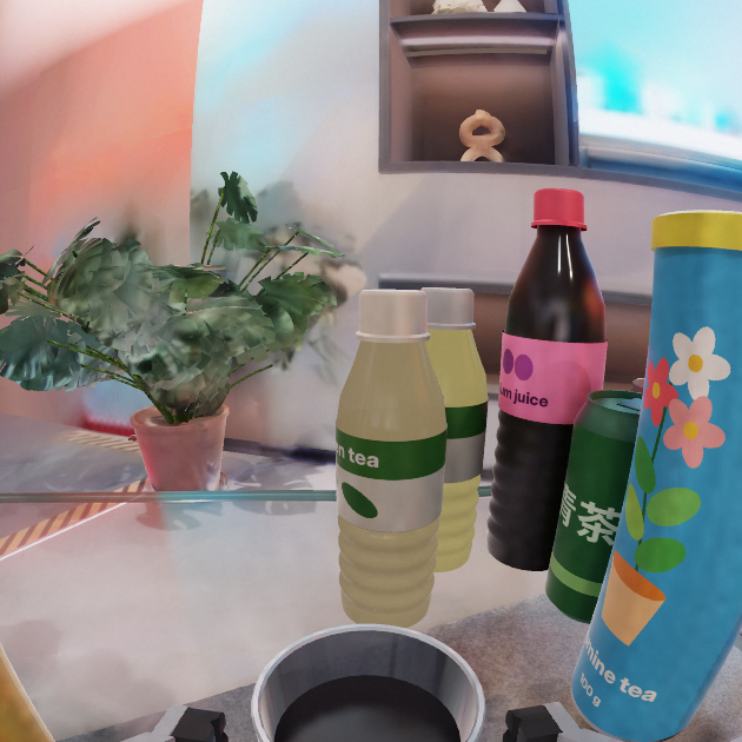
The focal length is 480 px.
<question>Is the robot's tool lined up with the point at (x=422, y=702), allowing 3 centimeters of error? Format: JSON</question>
<answer>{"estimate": true}</answer>
<question>Is the fingertip distance to the point at (x=540, y=393) shorter than 8 centimeters? Format: JSON</question>
<answer>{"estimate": false}</answer>
<question>I need to point straight at the point at (x=674, y=383). How much left/right, how much up/down? I need it in cm. Format: JSON Use signs: + is left and up.</question>
<answer>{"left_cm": -9.4, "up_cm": 9.7}</answer>
<question>What's the along-axis gap between the gripper tips and the point at (x=674, y=383)? I need it in cm. Format: JSON</question>
<answer>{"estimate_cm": 1.1}</answer>
<question>How far away along the pointing direction is the point at (x=422, y=702) from the gripper fingertips? I need it in cm. Format: JSON</question>
<answer>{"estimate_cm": 2.0}</answer>
